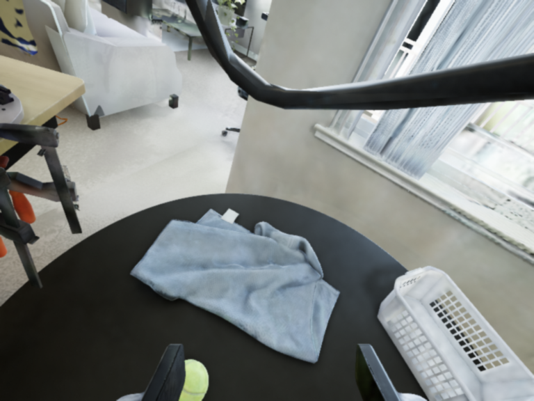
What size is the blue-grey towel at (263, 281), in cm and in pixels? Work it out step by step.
Real size ~ 43.9 cm
Edges: (160, 233), (330, 313)
Size in the image = sqrt((330 - 160)**2 + (313 - 233)**2) = 188 px
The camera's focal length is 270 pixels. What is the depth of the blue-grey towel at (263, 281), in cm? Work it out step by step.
Depth = focal length * real size / size in the image = 270 * 43.9 / 188 = 63.0 cm
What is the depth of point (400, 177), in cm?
97.0
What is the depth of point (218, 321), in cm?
55.2
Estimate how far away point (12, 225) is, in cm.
38.0
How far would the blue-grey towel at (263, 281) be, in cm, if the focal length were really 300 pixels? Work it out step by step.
Depth = focal length * real size / size in the image = 300 * 43.9 / 188 = 70.1 cm
